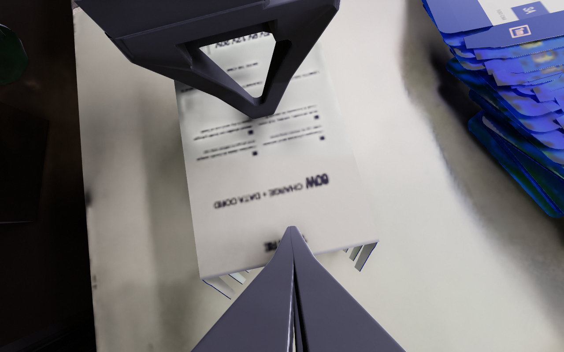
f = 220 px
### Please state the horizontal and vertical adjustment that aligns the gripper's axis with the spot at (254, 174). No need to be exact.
Left by 2 cm and up by 2 cm

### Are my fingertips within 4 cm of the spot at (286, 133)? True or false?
False

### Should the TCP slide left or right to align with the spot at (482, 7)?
Right

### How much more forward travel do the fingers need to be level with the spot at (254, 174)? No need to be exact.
3 cm

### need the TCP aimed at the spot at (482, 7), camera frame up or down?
Up

